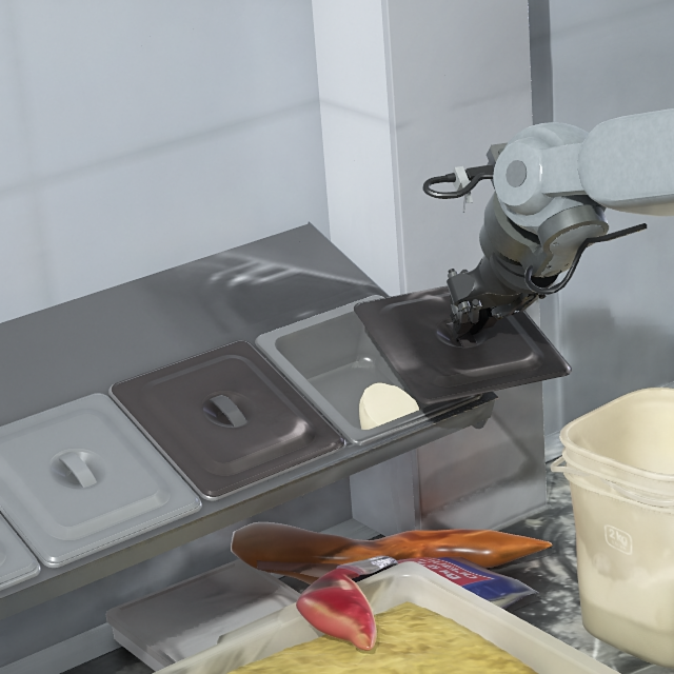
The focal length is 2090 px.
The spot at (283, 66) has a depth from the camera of 2.13 m.
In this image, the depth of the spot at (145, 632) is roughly 2.10 m.
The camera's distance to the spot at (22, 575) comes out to 1.75 m.
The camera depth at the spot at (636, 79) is 2.45 m.
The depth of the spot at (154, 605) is 2.15 m.
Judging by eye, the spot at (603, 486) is 1.99 m from the camera.
